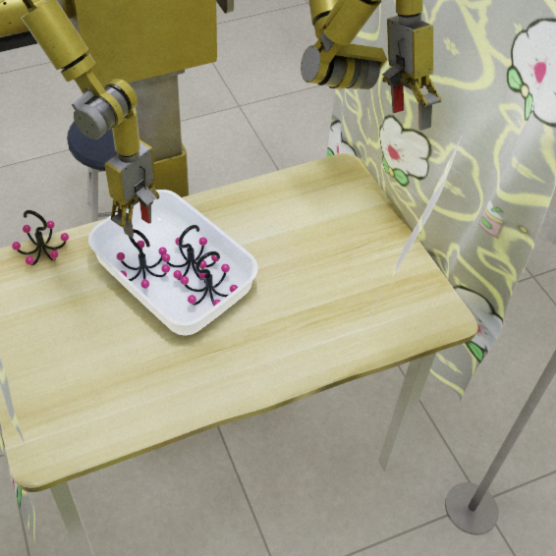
**Question:** Roughly how far is the spot at pixel (252,196) from the spot at pixel (240,242) in the actual scene?
**Answer:** Just about 0.15 meters.

**Question:** Judging from the image, how far is the spot at pixel (144,387) from the spot at pixel (261,389)?
**Answer:** I'd say 0.24 meters.

**Question:** How far away does the spot at pixel (86,318) sit from the point where this was shot?
**Answer:** Looks like 1.69 meters.

